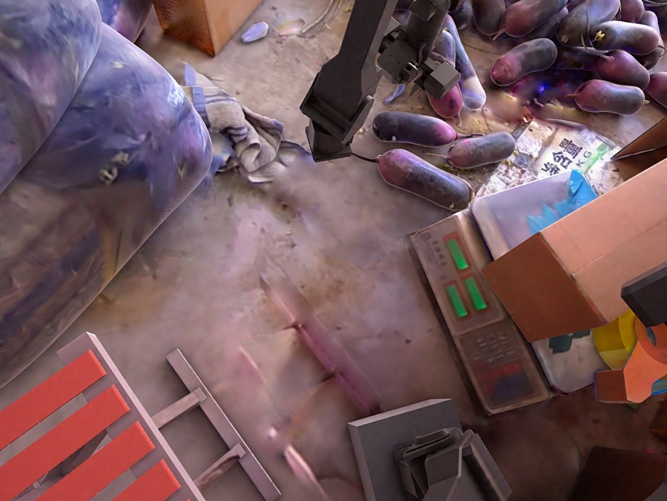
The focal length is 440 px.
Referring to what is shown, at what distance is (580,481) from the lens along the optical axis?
680mm

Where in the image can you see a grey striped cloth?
[237, 129]

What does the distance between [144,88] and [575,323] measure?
623mm

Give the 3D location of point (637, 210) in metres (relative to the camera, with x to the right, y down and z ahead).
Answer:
(0.380, -0.051, 0.548)

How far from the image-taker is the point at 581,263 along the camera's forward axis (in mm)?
518

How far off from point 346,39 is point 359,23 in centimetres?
2.8

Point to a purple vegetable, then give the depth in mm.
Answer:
[613, 66], 886 mm

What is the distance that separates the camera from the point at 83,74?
20.45 inches

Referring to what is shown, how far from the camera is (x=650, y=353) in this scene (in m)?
0.606

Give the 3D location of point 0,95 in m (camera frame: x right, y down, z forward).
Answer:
(-0.322, -0.150, 0.421)

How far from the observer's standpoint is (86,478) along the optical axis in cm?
37.0

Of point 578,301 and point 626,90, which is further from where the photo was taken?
point 626,90

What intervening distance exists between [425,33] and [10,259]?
670 mm

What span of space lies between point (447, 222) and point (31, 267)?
0.594 meters

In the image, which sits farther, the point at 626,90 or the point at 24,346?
the point at 626,90

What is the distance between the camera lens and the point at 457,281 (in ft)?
2.368

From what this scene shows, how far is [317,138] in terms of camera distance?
667 millimetres

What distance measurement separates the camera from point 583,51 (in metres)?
0.926

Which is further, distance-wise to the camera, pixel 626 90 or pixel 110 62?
pixel 626 90
